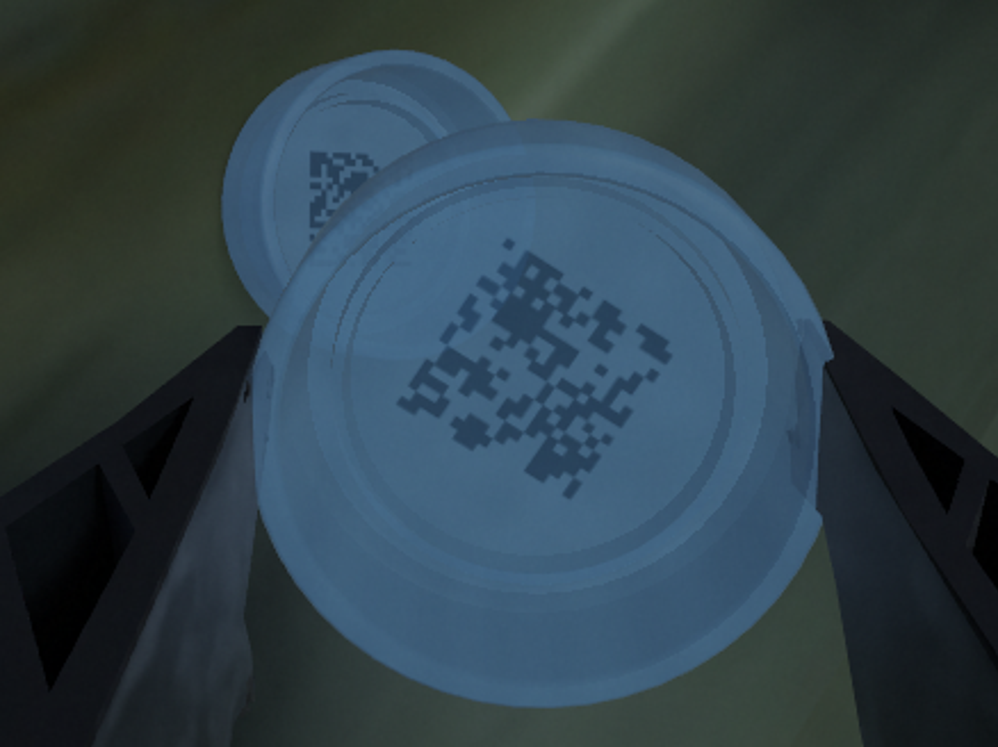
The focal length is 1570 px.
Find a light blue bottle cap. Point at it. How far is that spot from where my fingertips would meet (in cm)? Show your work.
Where the fingertips would meet: pixel (533, 431), depth ≈ 9.6 cm
Light blue bottle cap: pixel (582, 304), depth ≈ 9.5 cm
Forward = object depth - fingertip depth = 9.5 - 9.6 = -0.1 cm
Right of the fingertips ≈ 0.3 cm
Down from the fingertips ≈ -0.8 cm
Total distance = √(forward² + right² + down²) = √((-0.1)² + 0.3² + (-0.8)²) = 0.9 cm
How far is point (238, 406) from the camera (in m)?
0.08
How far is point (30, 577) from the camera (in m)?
0.07
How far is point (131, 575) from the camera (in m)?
0.06
